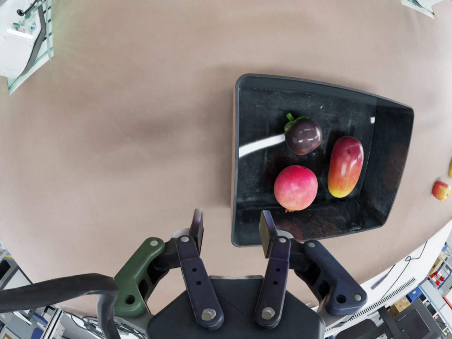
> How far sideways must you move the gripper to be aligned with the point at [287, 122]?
It's 10 cm to the right.
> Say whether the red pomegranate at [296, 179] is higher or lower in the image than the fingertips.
In the image, the red pomegranate at [296, 179] appears higher than the fingertips.
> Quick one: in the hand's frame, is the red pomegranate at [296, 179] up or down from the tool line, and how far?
The TCP, moving up or down in the gripper's own frame to center on the red pomegranate at [296, 179], needs to go 2 cm down.
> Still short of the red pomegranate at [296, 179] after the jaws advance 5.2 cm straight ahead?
yep
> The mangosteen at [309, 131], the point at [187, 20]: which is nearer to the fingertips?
It's the mangosteen at [309, 131].
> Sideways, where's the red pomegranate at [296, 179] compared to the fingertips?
11 cm to the right, more or less.
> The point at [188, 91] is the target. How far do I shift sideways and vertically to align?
The move is 7 cm to the left and 11 cm up.
